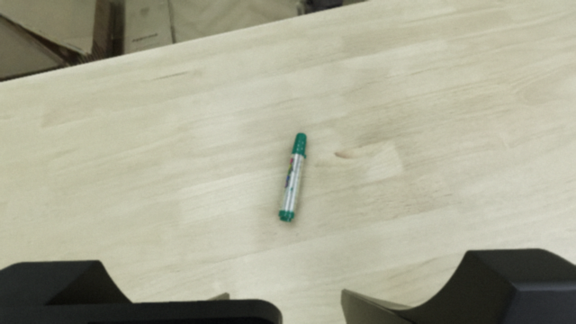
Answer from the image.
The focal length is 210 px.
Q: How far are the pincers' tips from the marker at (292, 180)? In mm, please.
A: roughly 141 mm
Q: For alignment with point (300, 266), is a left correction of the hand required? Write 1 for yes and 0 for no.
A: 0
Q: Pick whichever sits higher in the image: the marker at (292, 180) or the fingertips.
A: the marker at (292, 180)
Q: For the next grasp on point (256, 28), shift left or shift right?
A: left
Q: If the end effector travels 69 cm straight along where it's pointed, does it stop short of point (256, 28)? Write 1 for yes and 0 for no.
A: 0
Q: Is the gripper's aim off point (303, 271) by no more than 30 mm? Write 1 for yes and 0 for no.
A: 0
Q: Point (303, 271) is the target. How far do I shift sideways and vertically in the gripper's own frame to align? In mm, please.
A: right: 22 mm and down: 69 mm
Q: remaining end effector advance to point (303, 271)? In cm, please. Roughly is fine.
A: roughly 9 cm
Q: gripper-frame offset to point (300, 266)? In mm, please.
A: right: 18 mm, down: 65 mm and forward: 93 mm
